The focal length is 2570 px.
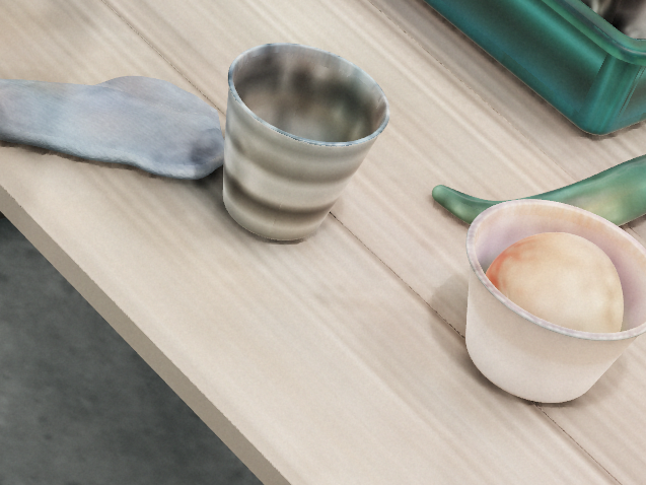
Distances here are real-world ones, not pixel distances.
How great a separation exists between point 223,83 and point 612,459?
299mm

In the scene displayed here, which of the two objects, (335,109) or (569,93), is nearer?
(335,109)

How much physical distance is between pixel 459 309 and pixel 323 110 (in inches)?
4.67

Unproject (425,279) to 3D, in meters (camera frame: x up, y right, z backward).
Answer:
(-0.018, 0.050, -1.253)

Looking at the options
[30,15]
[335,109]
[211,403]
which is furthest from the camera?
[30,15]

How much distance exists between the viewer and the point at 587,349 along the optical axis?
1.165m

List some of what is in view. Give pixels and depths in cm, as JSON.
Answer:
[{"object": "grey cloth", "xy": [63, 118], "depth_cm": 125.6}, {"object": "striped container", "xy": [293, 128], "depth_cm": 126.6}]

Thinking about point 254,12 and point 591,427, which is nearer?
point 591,427

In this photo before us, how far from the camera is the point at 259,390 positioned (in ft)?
3.798

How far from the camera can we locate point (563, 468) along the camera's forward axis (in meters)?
1.173

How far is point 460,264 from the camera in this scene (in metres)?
1.271

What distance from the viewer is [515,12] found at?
139.1 centimetres

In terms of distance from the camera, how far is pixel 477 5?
141.1cm

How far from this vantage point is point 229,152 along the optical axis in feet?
4.010

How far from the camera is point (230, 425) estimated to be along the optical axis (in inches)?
44.77

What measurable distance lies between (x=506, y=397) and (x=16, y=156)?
26.3cm

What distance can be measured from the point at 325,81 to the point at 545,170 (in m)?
0.158

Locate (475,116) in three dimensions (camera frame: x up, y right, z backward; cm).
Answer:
(6.7, 8.1, -137.5)
